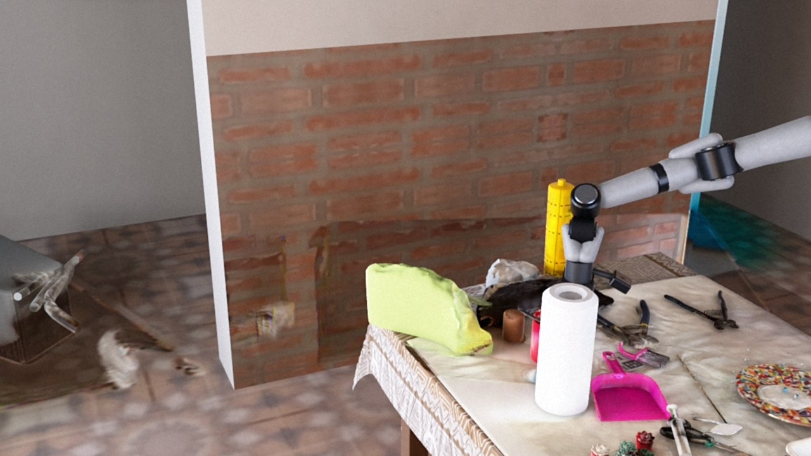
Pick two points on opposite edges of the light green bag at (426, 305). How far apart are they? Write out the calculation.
True span: about 26.1 cm
Edges: (366, 285), (478, 323)
Apparent span = sqrt((478 - 366)^2 + (323 - 285)^2) = 118 px
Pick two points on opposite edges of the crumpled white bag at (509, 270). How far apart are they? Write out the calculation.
True span: about 11.6 cm
Edges: (487, 273), (537, 268)
Apparent span = sqrt((537 - 487)^2 + (273 - 268)^2) = 50 px
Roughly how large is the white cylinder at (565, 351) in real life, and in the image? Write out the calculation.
True span: about 24.3 cm
Edges: (561, 415), (571, 283)
Apparent span = sqrt((571 - 561)^2 + (415 - 283)^2) = 132 px
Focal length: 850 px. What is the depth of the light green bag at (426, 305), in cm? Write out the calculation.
Depth = focal length * true span / apparent span = 850 * 26.1 / 118 = 188.0 cm
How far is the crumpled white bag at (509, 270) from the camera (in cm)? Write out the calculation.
Depth = focal length * true span / apparent span = 850 * 11.6 / 50 = 197.2 cm
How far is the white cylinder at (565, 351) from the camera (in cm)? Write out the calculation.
Depth = focal length * true span / apparent span = 850 * 24.3 / 132 = 156.5 cm
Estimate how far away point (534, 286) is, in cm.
191.6
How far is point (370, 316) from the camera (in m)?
1.880
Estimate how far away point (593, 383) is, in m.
1.626
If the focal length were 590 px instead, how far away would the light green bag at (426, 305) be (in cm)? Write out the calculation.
Depth = focal length * true span / apparent span = 590 * 26.1 / 118 = 130.5 cm
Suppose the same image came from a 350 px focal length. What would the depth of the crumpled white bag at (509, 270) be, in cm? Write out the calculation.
Depth = focal length * true span / apparent span = 350 * 11.6 / 50 = 81.2 cm
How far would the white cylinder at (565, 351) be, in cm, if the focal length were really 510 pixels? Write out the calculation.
Depth = focal length * true span / apparent span = 510 * 24.3 / 132 = 93.9 cm
